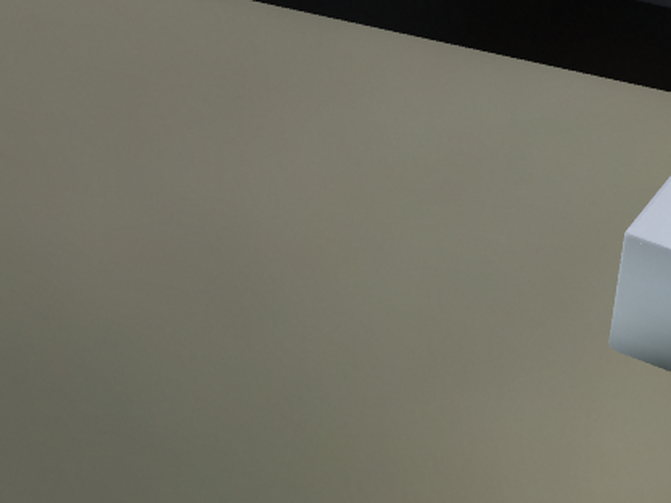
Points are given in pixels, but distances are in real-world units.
The direct distance between point [26, 195] and point [181, 318] works out to 8.5 centimeters.
The direct distance between point [256, 198] and point [419, 172] works out to 7.5 centimeters.
The direct distance between point [480, 285] and point [393, 196] works out to 5.2 centimeters.
Point [81, 426] has a depth from the camera of 114.6 centimeters.
In this image, the depth of point [393, 196] is roughly 101.1 centimeters.
From the viewpoint of this photo, point [480, 285] is 102.2 centimeters away.
